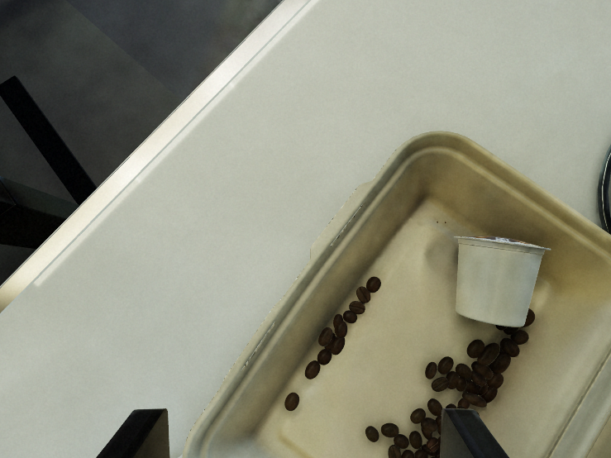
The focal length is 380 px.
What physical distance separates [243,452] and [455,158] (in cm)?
21.0

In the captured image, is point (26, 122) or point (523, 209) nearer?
point (523, 209)

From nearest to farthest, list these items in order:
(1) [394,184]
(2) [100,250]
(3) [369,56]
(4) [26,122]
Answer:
(1) [394,184] → (2) [100,250] → (3) [369,56] → (4) [26,122]

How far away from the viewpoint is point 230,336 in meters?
0.239

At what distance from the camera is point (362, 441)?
0.228m

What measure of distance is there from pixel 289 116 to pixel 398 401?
0.197m

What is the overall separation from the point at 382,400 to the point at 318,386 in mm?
40

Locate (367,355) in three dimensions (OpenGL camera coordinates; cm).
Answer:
(3.9, -7.9, -23.5)

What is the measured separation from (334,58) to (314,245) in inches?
5.70

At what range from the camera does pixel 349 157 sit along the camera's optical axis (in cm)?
25.7

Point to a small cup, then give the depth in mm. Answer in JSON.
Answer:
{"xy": [489, 263], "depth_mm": 203}

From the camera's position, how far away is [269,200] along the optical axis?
0.252 meters

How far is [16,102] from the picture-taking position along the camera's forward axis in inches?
40.85

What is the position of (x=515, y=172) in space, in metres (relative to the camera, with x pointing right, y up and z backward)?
(0.116, 0.031, -0.209)

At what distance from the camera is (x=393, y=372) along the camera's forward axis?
0.234 metres

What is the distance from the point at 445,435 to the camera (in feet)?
0.277

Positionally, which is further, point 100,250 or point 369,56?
point 369,56

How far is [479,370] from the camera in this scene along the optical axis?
0.754ft
